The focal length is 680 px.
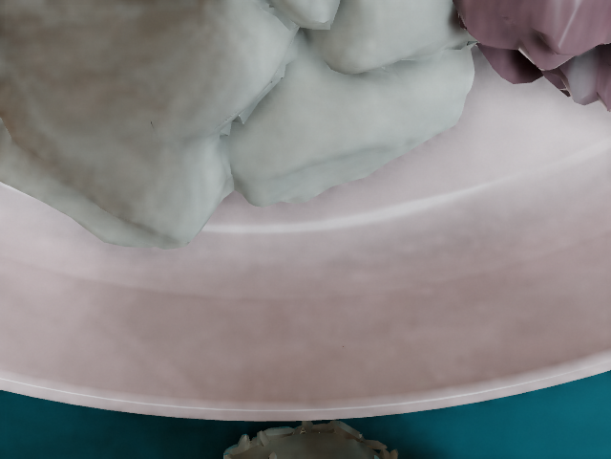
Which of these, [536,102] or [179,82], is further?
[536,102]

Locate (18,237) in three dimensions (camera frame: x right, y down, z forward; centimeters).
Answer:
(-3.3, 0.1, 7.9)

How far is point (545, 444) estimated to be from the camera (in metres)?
0.098

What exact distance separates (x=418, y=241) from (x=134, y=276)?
3.4cm

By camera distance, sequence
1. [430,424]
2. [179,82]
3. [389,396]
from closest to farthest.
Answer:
1. [179,82]
2. [389,396]
3. [430,424]

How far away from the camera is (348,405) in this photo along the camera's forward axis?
0.215 ft

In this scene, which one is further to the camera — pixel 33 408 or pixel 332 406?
pixel 33 408

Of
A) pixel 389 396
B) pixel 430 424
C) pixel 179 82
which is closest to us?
pixel 179 82

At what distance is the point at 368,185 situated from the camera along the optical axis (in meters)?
0.080

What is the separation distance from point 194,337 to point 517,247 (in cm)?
3.8

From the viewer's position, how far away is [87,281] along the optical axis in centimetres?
7.8

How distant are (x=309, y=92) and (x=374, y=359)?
0.112 ft

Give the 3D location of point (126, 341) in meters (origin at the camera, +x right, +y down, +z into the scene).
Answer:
(-0.019, 0.012, 0.071)

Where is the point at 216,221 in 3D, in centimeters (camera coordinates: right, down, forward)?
(-1.1, -0.1, 8.2)

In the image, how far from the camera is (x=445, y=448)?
0.325ft

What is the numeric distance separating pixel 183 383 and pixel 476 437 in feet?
0.164

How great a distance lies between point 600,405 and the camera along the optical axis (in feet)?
0.314

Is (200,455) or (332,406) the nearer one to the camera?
(332,406)

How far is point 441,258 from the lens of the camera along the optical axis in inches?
3.13

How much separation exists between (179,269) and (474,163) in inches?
1.44

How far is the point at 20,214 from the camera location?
8.1 centimetres

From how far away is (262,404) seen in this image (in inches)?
2.60
